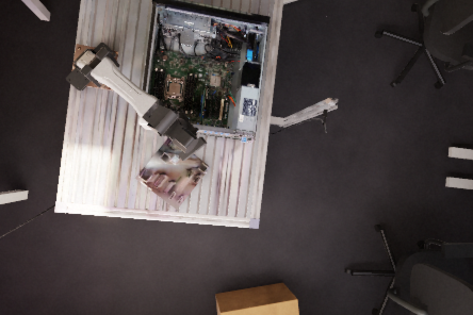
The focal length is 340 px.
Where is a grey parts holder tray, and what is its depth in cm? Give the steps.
Pixel: (182, 180)
Edge pixels: (152, 156), (193, 188)
Apparent size = sqrt((193 - 152)^2 + (188 - 156)^2) = 52 px
True size ≈ 21.0 cm
Depth = focal length * true size / apparent size = 340 * 21.0 / 52 = 137.3 cm
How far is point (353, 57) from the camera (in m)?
2.410
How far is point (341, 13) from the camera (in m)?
2.400
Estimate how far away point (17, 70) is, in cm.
201.2
